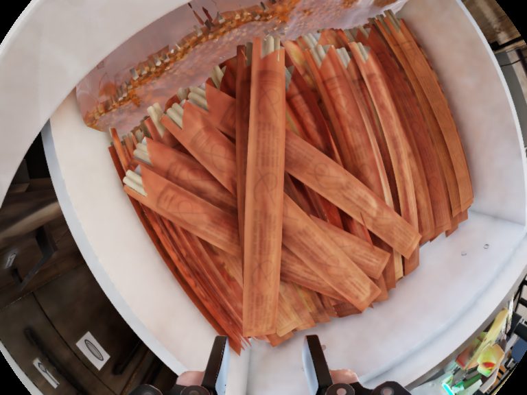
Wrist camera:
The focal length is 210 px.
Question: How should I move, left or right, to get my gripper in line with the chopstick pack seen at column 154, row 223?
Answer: Left

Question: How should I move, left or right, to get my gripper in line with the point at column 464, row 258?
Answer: Right

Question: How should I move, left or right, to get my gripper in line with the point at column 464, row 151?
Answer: Right

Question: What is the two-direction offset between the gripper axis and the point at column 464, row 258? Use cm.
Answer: 19.6 centimetres to the right, 2.0 centimetres up

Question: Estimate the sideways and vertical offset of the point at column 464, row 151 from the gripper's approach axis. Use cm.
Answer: 22.7 centimetres to the right, 13.0 centimetres up

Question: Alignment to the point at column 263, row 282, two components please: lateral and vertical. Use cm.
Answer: 0.2 centimetres to the left, 2.5 centimetres up

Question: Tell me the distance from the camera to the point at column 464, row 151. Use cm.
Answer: Approximately 15.6 centimetres

